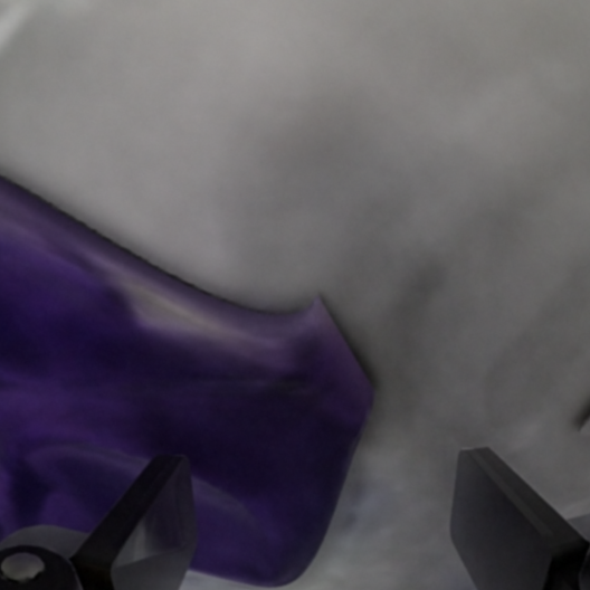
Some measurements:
Looking at this photo, what's the depth of pixel x=437, y=170 (centimeters)? Digits only. -> 7
Could you estimate how far pixel x=30, y=371 is from the camera (centimeters)? Digits only. -> 8
How far does pixel x=334, y=85 lie from the point of view of this shot (centimeters)? Digits only. -> 7
Kindly provide the distance between pixel x=178, y=428 and pixel x=30, y=276. In centimeters, please. Digits only. -> 4
depth of pixel x=178, y=428
In centimeters, please. Digits only. -> 9
If I'm looking through this camera, how far away is pixel x=338, y=319 (centimeters)? Digits only. -> 8
